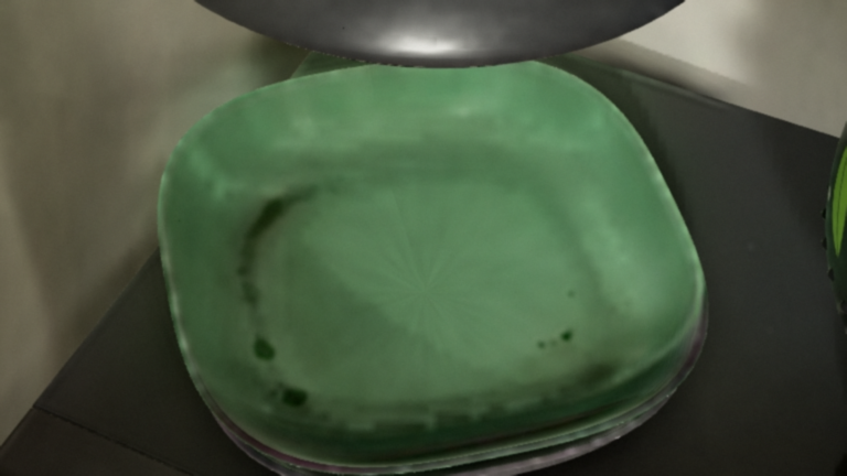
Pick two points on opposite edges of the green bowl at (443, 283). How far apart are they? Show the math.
Physical span ≈ 13.5 cm
Opposite edges: (171, 312), (679, 211)
Span in pixels = √((679 − 171)² + (312 − 211)²) = 518 px
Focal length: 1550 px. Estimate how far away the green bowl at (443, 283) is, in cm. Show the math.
Distance from the camera = focal length × physical span / span in pixels = 1550 × 13.5 / 518 = 40.4 cm
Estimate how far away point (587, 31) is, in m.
0.253
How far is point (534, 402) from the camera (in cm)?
39.0
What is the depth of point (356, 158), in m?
0.442
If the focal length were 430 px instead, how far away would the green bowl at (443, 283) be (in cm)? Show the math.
Distance from the camera = focal length × physical span / span in pixels = 430 × 13.5 / 518 = 11.2 cm
